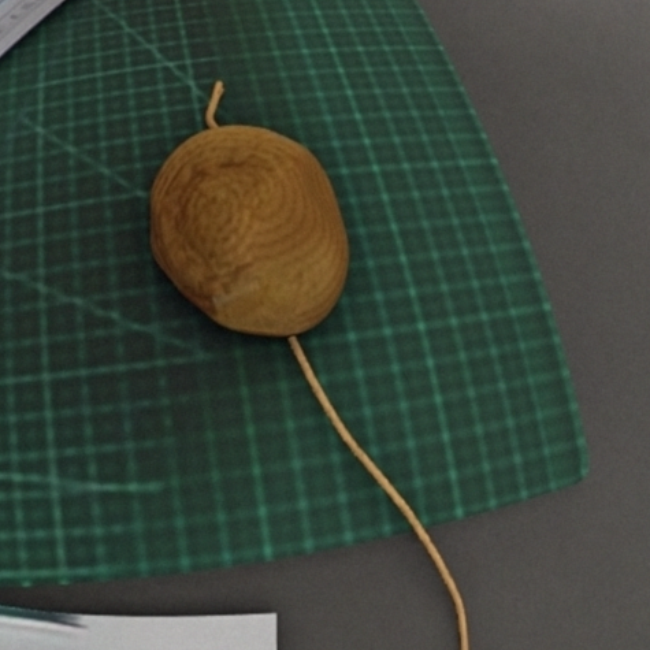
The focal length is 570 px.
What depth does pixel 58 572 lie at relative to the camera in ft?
0.387

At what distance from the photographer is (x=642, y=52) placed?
0.226 m

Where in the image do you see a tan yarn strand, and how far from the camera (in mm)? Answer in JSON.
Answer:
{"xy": [420, 533], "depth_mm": 134}

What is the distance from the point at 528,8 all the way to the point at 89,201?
204 millimetres

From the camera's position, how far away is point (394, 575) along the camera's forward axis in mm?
136

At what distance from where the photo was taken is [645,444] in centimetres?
16.1

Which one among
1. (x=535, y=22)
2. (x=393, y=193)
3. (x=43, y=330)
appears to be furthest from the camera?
(x=535, y=22)

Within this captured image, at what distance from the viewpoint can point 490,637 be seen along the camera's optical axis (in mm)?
135

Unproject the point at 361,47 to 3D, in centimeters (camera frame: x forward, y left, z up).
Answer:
(18.6, -1.7, 9.7)

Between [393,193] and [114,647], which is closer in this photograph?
[114,647]

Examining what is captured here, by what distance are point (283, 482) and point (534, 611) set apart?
0.081 m

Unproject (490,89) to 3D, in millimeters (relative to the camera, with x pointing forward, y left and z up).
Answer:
(195, -65, 85)

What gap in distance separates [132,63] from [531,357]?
0.155m

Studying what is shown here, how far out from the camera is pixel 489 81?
0.196 meters

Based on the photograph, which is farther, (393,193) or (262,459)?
(393,193)

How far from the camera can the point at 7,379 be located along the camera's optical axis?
5.12 inches

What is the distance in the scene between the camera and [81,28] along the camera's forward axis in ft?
0.561

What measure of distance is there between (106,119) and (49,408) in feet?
0.299
